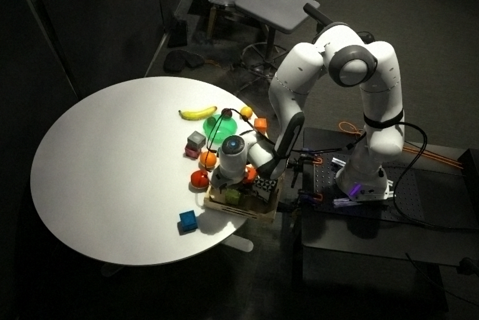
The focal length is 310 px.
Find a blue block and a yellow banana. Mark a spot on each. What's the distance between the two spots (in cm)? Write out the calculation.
Blue block: pixel (189, 225), depth ≈ 116.5 cm
Yellow banana: pixel (188, 116), depth ≈ 148.8 cm
Gap in the image plane ≈ 46.5 cm
Depth gap = 148.8 − 116.5 = 32.3 cm
Total distance = √(gap in the image plane² + depth gap²) = √(46.5² + 32.3²) = 56.6 cm
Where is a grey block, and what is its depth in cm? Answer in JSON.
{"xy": [195, 143], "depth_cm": 130.8}
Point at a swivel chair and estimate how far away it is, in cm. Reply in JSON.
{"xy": [279, 13], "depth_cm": 213.9}
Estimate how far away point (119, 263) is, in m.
1.098
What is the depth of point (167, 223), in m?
1.200
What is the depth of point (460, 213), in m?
1.326
